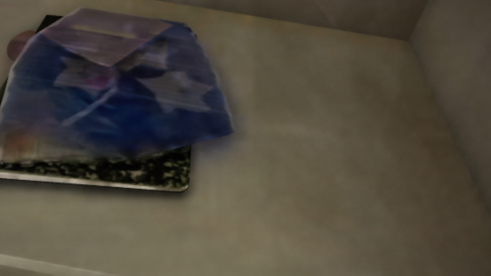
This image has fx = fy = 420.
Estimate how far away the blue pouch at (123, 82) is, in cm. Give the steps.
Physical span ~ 20.7 cm
Edges: (6, 87), (219, 79)
Span in the image = sqrt((219 - 6)**2 + (87 - 79)**2) = 213 px
Distance from the camera = focal length * physical span / span in the image = 420 * 20.7 / 213 = 40.8 cm
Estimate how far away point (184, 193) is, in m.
0.350
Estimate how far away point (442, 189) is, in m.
0.383
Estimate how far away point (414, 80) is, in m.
0.515
